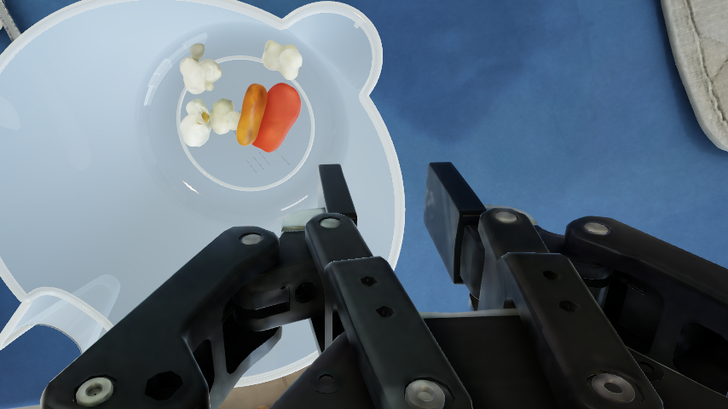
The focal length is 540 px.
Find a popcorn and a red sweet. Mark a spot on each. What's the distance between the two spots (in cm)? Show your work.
Popcorn: at (198, 117), depth ≈ 26.5 cm
Red sweet: at (274, 129), depth ≈ 26.6 cm
Gap in the image plane ≈ 3.8 cm
Depth gap = 26.6 - 26.5 = 0.1 cm
Distance = sqrt(gap in the image plane^2 + depth gap^2) = sqrt(3.8^2 + 0.1^2) = 3.8 cm
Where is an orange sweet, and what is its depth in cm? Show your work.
Pixel: (257, 95)
Edges: (243, 146), (259, 83)
Size in pixels = sqrt((259 - 243)^2 + (146 - 83)^2) = 65 px
Real size ≈ 3.1 cm
Depth = focal length * real size / size in pixels = 540 * 3.1 / 65 = 25.8 cm
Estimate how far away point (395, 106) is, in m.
0.270
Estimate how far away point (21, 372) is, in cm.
33.7
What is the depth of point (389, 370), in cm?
7.6
